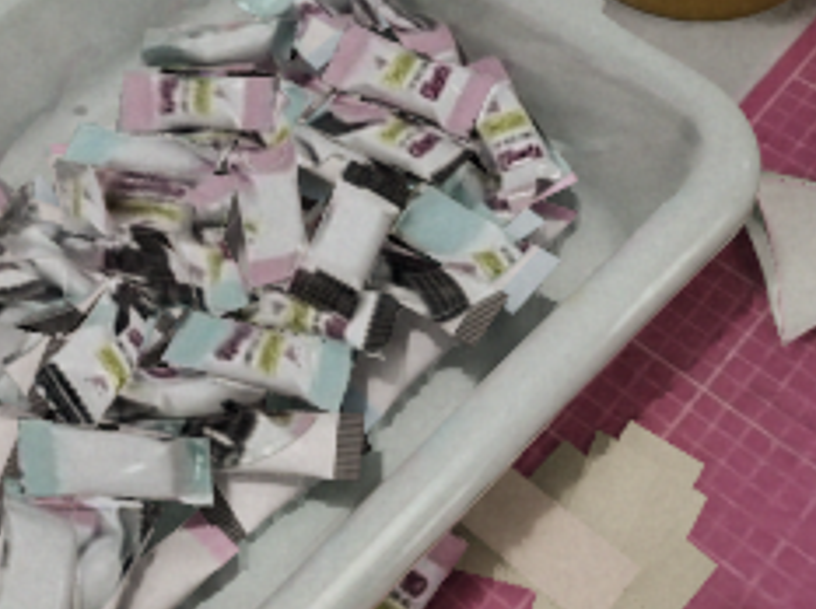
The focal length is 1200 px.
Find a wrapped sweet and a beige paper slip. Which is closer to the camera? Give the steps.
Wrapped sweet: pixel (159, 113), depth ~ 48.3 cm
Beige paper slip: pixel (516, 509), depth ~ 42.1 cm
Depths: 42.1 < 48.3
Closer to the camera: beige paper slip
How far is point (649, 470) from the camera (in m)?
0.43
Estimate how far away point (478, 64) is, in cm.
48.8
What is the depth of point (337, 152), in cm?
47.4
